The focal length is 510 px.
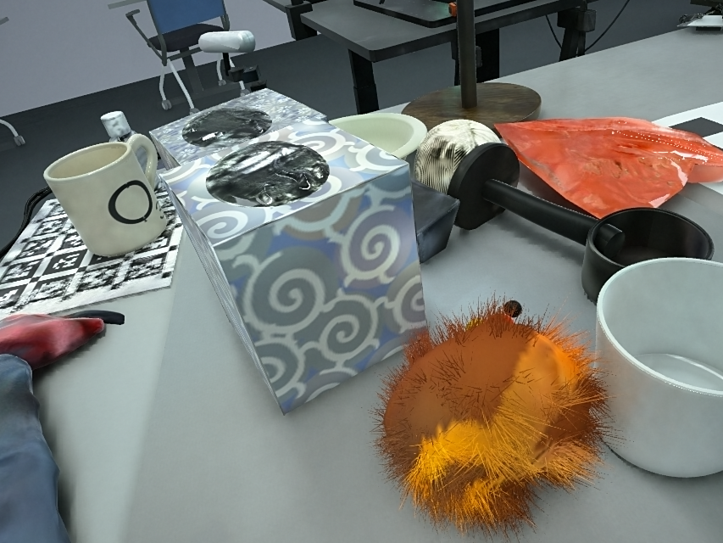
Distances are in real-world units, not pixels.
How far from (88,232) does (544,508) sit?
1.526 feet

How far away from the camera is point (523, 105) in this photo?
61.5 cm

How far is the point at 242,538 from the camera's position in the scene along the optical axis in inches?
10.13

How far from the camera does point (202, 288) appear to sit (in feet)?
1.455

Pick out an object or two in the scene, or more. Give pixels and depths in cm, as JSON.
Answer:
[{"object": "orange furry toy", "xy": [480, 383], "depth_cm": 21.3}, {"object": "orange plastic bag", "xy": [605, 151], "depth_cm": 46.3}, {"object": "patterned tissue box", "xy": [348, 232], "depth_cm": 27.4}, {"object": "beige mug", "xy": [115, 194], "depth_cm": 48.6}]

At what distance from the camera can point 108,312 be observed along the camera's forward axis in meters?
0.442

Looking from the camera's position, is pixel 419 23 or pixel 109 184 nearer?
pixel 109 184

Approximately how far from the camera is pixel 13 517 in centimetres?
25.9

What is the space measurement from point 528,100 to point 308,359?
0.472m

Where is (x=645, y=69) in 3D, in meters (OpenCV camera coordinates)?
(0.380, -0.270, 0.702)

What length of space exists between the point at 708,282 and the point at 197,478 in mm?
293

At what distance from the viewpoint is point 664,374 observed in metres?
0.292

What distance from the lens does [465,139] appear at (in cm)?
44.4

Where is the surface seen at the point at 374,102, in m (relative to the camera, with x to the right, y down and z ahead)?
(0.049, -0.668, 2.028)

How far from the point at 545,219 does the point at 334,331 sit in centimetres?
18.9

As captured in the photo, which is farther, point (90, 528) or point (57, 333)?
point (57, 333)

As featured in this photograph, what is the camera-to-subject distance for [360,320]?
312 mm
